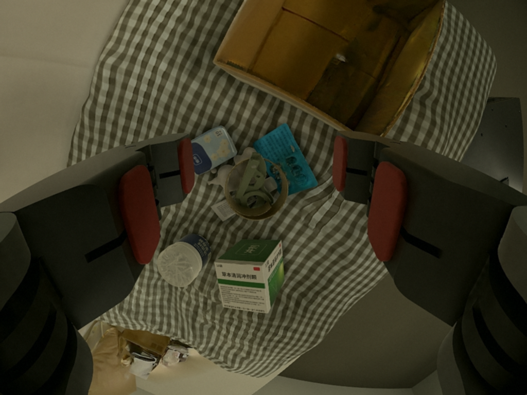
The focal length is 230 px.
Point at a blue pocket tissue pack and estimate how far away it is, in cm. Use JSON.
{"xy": [210, 145], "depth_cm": 31.1}
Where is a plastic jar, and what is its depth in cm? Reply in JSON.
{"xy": [173, 265], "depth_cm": 30.7}
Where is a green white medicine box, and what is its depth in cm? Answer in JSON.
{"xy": [242, 274], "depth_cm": 27.3}
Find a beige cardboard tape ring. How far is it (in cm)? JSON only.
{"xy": [249, 215], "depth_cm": 30.2}
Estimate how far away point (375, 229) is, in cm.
8.3
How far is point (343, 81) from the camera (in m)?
0.27
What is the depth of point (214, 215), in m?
0.38
